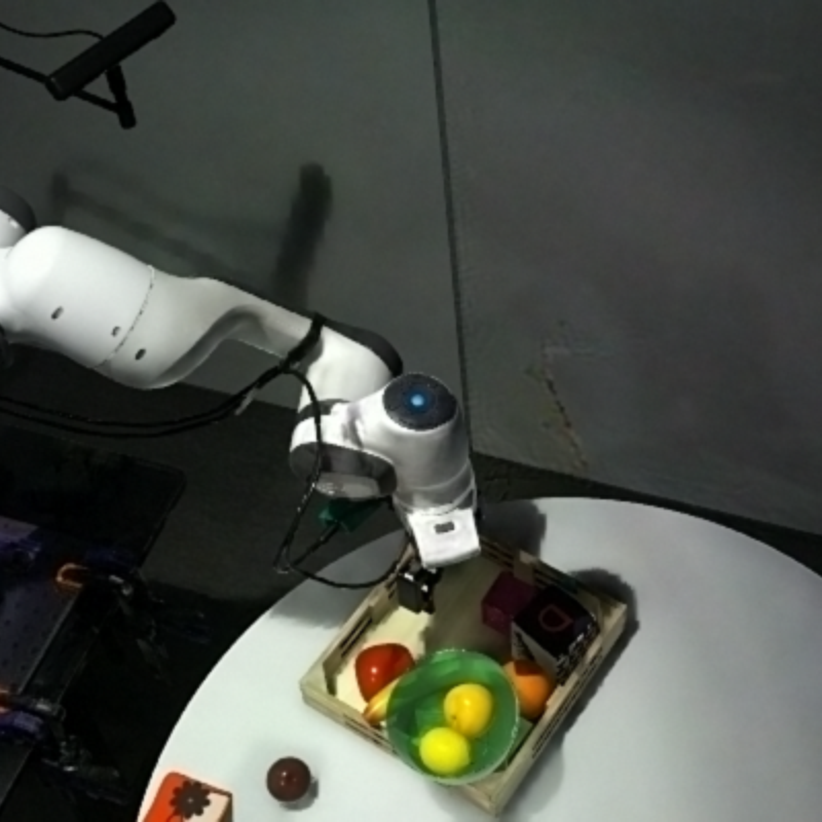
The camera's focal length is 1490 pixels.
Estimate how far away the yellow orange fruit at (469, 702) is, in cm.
165.9
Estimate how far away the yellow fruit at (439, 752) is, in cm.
168.7
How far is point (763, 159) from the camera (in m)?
2.174
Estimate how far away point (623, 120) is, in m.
2.194
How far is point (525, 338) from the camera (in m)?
2.646
